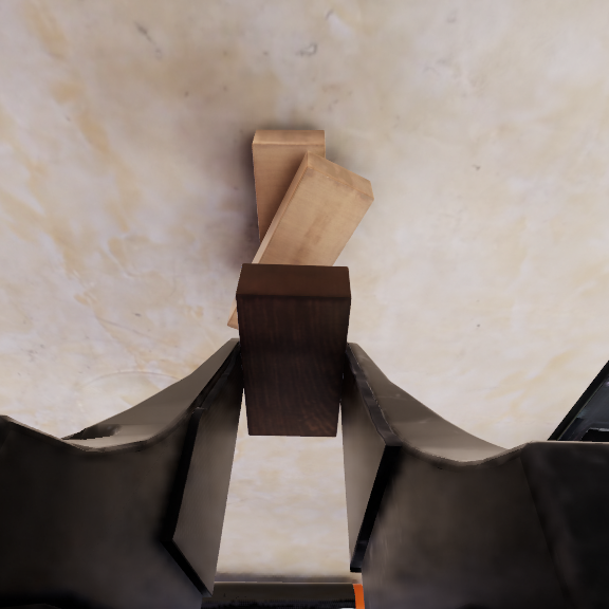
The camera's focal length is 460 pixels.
What is the projected distance from the fingertips to the light wooden block at (326, 228) along the approach direction?
1.6 inches in the pointing direction.
The light wooden block at (326, 228), left or right of the fingertips, and how much?
Best guess: 0.4 inches to the right.
